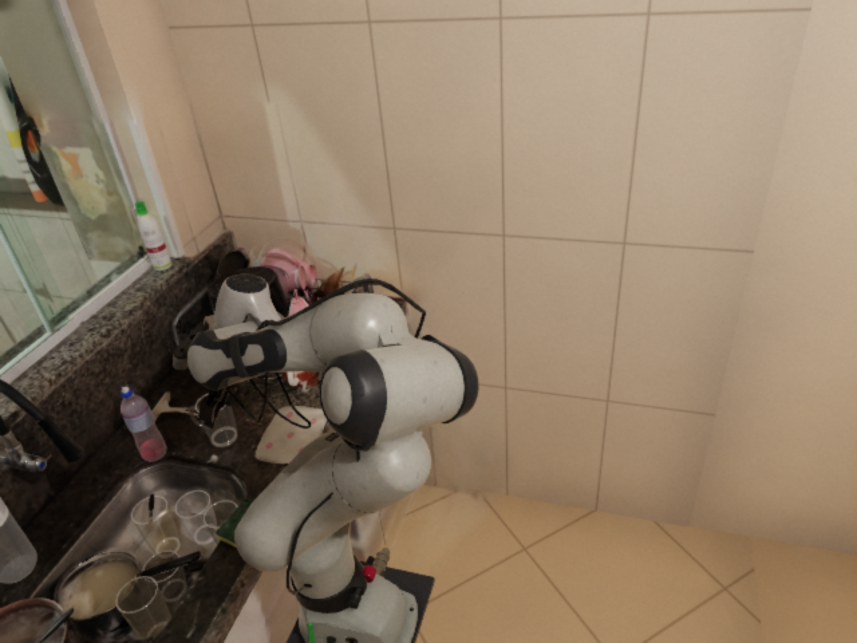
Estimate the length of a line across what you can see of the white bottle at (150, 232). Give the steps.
Real span ≈ 20.5 cm
Edges: (139, 201), (164, 270)
Span in pixels = √((164 - 139)² + (270 - 201)²) = 73 px
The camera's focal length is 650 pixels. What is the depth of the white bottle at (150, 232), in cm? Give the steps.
Depth = focal length · real span / span in pixels = 650 · 20.5 / 73 = 182.5 cm
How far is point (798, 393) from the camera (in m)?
1.872
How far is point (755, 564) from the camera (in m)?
2.162
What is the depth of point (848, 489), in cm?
201.7
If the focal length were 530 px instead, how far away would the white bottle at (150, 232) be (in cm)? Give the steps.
Depth = focal length · real span / span in pixels = 530 · 20.5 / 73 = 148.8 cm
